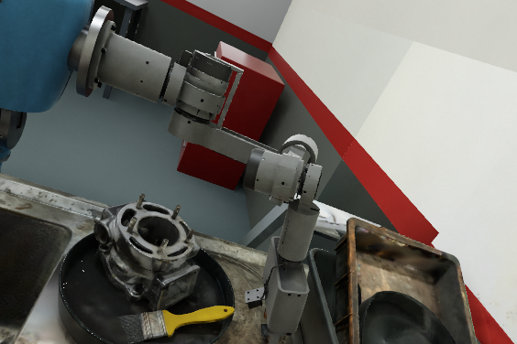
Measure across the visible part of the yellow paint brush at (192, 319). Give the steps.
Real size ≈ 16.4 cm
Edges: (123, 330), (232, 314)
Apparent size = √((232 − 123)² + (330 − 314)²) = 110 px
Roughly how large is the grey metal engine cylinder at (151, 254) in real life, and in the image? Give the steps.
Real size ≈ 18.3 cm
Edges: (124, 203), (176, 302)
Apparent size = √((176 − 124)² + (302 − 203)²) = 112 px
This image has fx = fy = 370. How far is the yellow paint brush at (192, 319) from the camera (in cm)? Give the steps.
Depth = focal length × real size ÷ apparent size = 370 × 16.4 ÷ 110 = 55.2 cm
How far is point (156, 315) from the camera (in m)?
0.554
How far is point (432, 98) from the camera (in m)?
1.237
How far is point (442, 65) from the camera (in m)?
1.244
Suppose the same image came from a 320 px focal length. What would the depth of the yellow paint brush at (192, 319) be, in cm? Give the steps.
Depth = focal length × real size ÷ apparent size = 320 × 16.4 ÷ 110 = 47.7 cm
